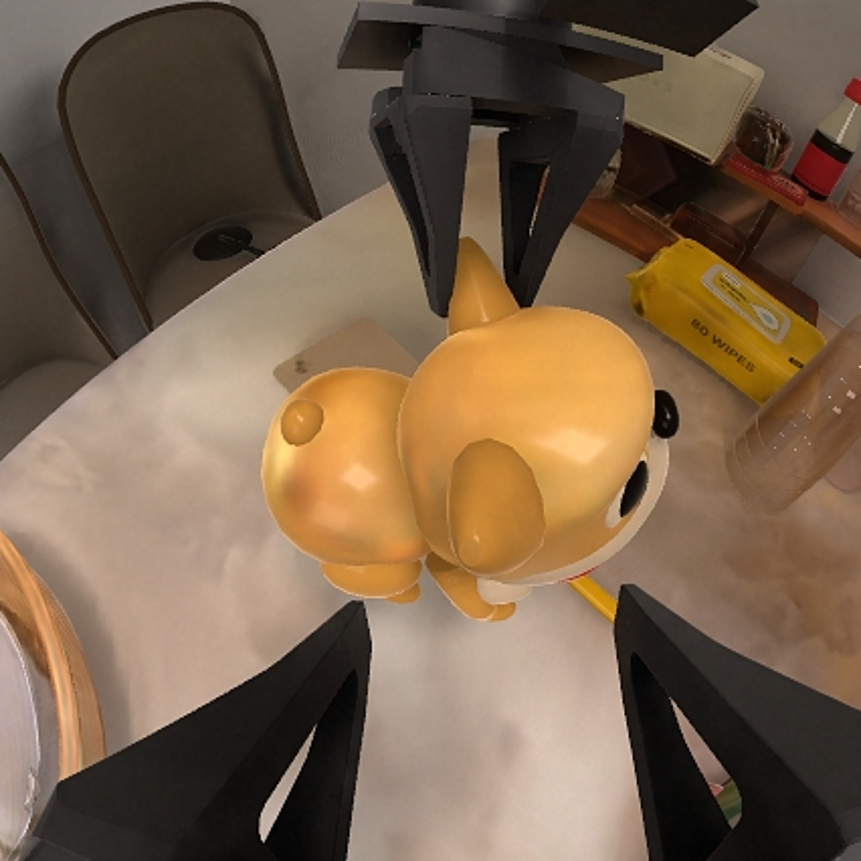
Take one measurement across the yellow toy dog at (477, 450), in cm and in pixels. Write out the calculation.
True span ≈ 13.2 cm
Endpoints: (332, 584), (614, 325)
Span in pixels = √((614 − 332)² + (584 − 325)²) = 383 px
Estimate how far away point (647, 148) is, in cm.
59.9
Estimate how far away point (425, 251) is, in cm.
18.6
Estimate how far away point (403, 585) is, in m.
0.19
